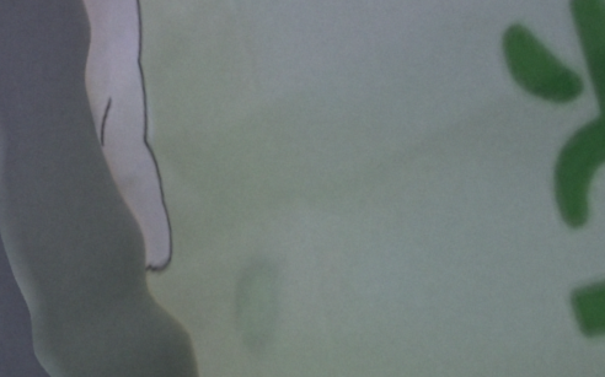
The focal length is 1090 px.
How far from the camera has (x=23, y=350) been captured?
1.76 metres

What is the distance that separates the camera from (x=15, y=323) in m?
1.77

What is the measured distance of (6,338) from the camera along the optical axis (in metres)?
1.76

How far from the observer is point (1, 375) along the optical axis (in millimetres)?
1737

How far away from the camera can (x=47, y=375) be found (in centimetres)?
177.0
